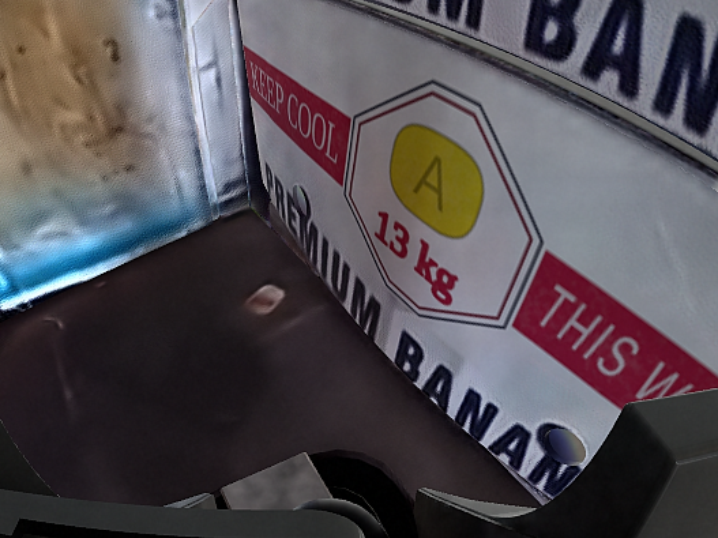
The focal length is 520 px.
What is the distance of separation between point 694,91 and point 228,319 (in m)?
0.380

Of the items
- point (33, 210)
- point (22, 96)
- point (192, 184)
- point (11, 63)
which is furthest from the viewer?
point (192, 184)

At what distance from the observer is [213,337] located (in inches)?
16.52

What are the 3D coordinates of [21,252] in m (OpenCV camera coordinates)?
(-0.300, -0.015, 0.399)

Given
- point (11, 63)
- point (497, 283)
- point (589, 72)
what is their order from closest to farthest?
point (589, 72) → point (497, 283) → point (11, 63)

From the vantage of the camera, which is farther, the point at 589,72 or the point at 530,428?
the point at 530,428

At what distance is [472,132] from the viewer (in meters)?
0.248

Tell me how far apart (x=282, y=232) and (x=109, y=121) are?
0.730 ft

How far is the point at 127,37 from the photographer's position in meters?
0.357

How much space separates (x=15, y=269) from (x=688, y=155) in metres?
0.498

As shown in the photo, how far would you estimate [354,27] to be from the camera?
0.948 feet

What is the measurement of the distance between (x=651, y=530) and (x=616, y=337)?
0.189 m

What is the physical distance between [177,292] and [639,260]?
1.264ft

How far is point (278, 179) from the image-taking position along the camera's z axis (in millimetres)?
456

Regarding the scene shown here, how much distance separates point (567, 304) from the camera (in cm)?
23.5

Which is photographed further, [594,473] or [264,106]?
[264,106]

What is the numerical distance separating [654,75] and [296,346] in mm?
327

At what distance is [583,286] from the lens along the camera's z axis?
225mm

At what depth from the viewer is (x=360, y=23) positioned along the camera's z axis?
0.932 feet

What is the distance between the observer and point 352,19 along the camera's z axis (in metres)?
0.288

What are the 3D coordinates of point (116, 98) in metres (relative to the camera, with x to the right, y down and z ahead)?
(-0.198, -0.141, 0.383)

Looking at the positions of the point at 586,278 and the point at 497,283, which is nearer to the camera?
the point at 586,278

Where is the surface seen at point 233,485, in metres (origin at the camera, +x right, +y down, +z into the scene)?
(-0.049, 0.086, 0.192)
